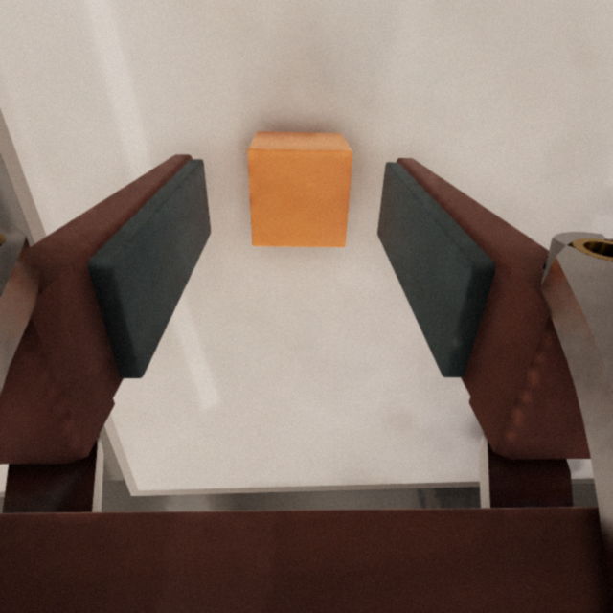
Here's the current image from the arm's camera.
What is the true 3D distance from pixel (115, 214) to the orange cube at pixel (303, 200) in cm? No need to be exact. 6 cm
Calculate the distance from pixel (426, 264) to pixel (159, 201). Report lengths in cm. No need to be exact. 5 cm
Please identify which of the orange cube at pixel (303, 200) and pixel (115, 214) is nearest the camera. Pixel (115, 214)
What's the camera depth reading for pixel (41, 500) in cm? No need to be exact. 5 cm
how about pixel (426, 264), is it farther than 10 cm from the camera No
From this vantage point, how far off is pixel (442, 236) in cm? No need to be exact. 6 cm
